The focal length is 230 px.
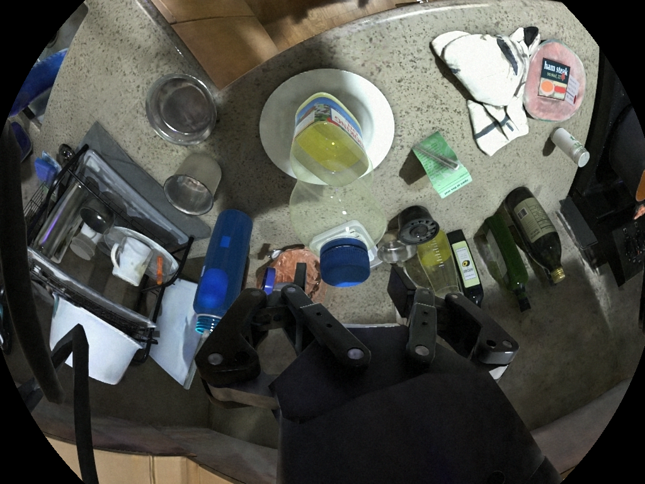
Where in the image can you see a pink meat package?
(543, 99)

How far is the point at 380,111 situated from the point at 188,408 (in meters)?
1.03

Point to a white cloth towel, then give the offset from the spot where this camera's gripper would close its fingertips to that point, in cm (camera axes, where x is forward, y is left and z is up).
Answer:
(499, 60), offset (1.8, -23.8, 28.8)

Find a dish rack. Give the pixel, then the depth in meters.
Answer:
[95,299], 0.376 meters

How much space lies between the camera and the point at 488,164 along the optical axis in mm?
397

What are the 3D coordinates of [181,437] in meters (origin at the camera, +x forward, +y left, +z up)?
(0.429, 0.420, -0.583)

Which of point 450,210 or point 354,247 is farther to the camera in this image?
point 450,210

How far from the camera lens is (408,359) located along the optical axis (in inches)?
2.94

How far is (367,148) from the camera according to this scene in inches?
14.97

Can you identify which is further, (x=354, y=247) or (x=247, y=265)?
(x=247, y=265)

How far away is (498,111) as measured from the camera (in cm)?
28.2

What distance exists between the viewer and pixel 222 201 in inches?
19.69

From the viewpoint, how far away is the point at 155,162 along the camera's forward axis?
0.39m

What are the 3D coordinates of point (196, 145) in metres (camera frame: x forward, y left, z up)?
(0.374, 0.239, 0.184)

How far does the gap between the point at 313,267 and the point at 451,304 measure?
0.49 meters

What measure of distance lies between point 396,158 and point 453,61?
0.703ft

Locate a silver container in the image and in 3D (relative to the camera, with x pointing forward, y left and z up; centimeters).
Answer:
(193,190), at (43.9, 27.7, 11.1)

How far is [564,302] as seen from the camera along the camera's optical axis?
1.207ft

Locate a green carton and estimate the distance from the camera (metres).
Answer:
(439,153), 0.329 metres

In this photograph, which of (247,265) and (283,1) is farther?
(283,1)

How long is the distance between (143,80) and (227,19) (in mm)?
396

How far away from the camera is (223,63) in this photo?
0.37 m
